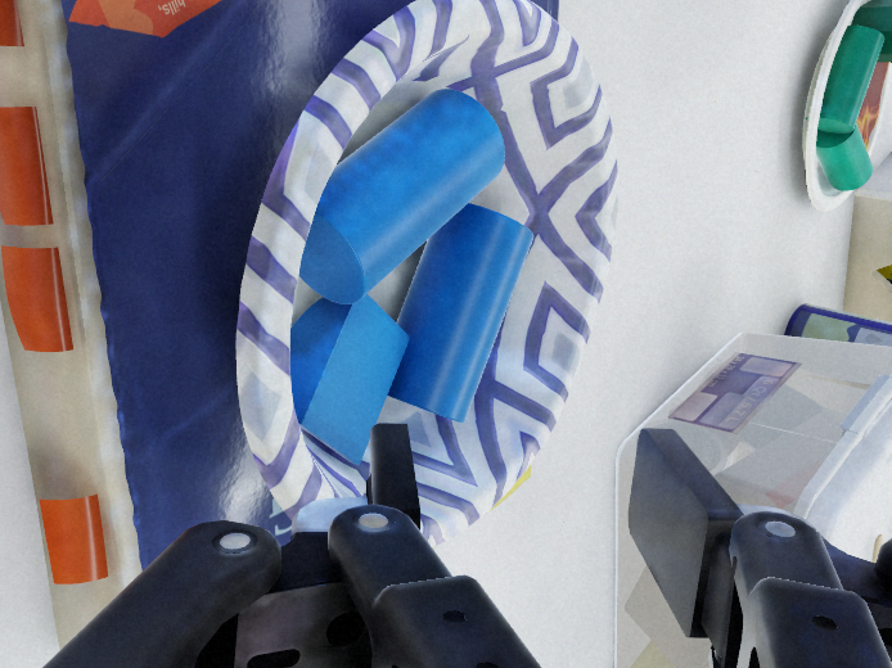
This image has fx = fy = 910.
The lateral shift required before the jaws line up with the blue cylinder located at (408, 192) is 1.8 cm left.
The lateral shift required before the jaws line up with the spot at (695, 0) is 13.8 cm right.
The lateral shift required before the jaws line up with the spot at (422, 317) is 1.3 cm left.
The lateral shift required before the jaws line up with the spot at (695, 192) is 15.8 cm right.
